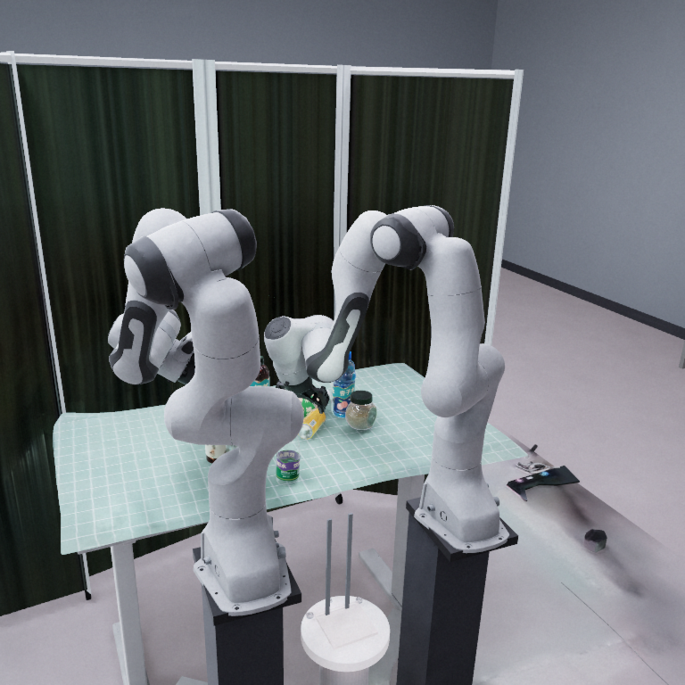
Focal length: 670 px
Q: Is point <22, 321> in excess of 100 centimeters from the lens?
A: yep
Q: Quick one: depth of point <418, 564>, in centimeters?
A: 159 centimeters
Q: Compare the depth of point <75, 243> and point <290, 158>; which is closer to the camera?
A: point <75, 243>
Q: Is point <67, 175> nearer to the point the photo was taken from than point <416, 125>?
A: yep
